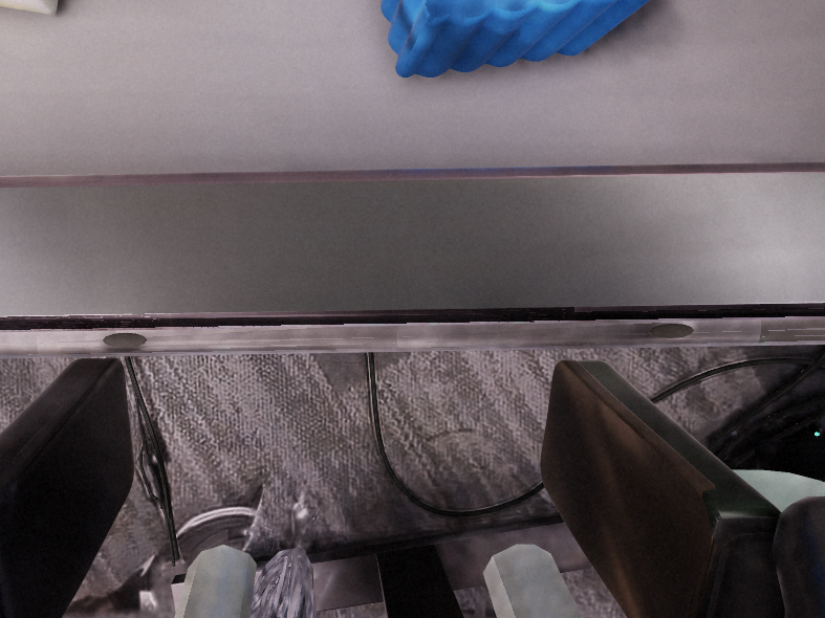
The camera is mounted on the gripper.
Q: How far left or right should I steer the arm to line up with the spot at <533, 91>? Tell me briefly.
A: Something like 46 mm to the right.
Q: For the tool to point directly at the spot at <533, 91>, does it move up or down in the camera picture? Tell me briefly.
A: Up, in the image.
Q: how far is the spot at <533, 91> in front of gripper along the direction its pointing
Tell me briefly.
A: 58 mm from the fingertips.
